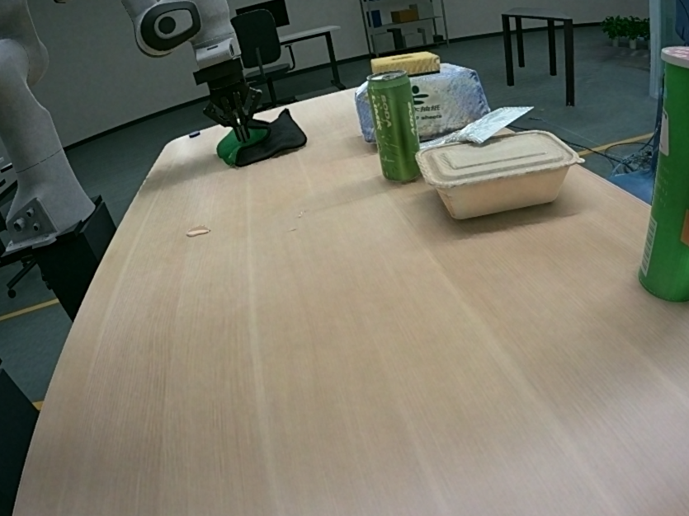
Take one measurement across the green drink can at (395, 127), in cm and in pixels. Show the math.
Real size ≈ 15.4 cm
Edge pixels: (386, 70), (404, 181)
Size in pixels = √((404 − 386)² + (181 − 70)²) = 112 px
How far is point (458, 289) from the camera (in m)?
0.38
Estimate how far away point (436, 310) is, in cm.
36.4
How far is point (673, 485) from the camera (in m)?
0.18
